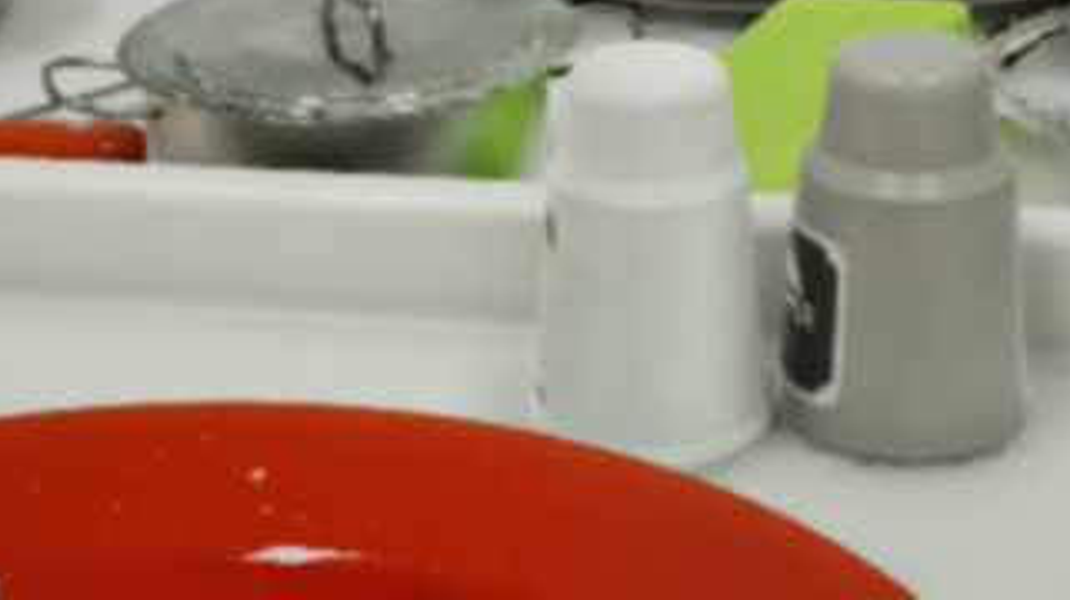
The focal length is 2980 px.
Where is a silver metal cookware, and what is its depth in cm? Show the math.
Pixel: (468, 35)
Opposite edges: (130, 40), (576, 40)
Apparent span = 576 − 130 = 446 px
True span ≈ 9.8 cm
Depth = focal length × true span ÷ apparent span = 2980 × 9.8 ÷ 446 = 65.5 cm
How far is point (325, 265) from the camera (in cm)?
59.4
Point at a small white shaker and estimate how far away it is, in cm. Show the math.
Pixel: (688, 268)
Opposite edges: (540, 313), (756, 309)
Apparent span = √((756 − 540)² + (313 − 309)²) = 216 px
True span ≈ 3.9 cm
Depth = focal length × true span ÷ apparent span = 2980 × 3.9 ÷ 216 = 53.8 cm
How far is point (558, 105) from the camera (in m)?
0.723
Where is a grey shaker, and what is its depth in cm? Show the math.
Pixel: (891, 358)
Opposite edges: (900, 462), (906, 153)
Apparent span = √((906 − 900)² + (462 − 153)²) = 309 px
True span ≈ 5.6 cm
Depth = focal length × true span ÷ apparent span = 2980 × 5.6 ÷ 309 = 54.0 cm
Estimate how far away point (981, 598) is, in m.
0.489
